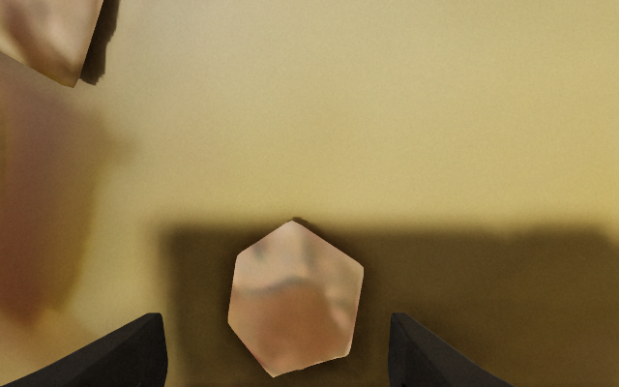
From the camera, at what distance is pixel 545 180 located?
0.10 metres

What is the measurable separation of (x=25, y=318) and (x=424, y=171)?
9.5 centimetres

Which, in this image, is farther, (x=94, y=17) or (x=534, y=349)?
(x=534, y=349)

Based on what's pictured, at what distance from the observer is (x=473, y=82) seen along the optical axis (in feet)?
0.31

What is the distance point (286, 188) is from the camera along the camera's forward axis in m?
0.10

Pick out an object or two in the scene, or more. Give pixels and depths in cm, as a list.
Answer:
- small pinkish meat scrap (280, 282): 10.5 cm

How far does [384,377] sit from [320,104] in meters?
0.07

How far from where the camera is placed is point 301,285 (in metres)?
0.10

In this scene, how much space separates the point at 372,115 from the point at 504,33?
28mm

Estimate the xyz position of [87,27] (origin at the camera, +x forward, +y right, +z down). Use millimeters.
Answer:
(84, -37, -28)

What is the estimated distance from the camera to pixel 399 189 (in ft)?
0.34

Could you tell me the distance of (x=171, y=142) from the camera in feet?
0.33

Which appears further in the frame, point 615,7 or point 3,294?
point 3,294

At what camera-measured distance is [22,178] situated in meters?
0.10

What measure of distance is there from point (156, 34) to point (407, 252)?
6.6 centimetres

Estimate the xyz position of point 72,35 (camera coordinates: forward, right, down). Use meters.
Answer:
(0.083, -0.039, -0.026)

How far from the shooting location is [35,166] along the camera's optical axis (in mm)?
102
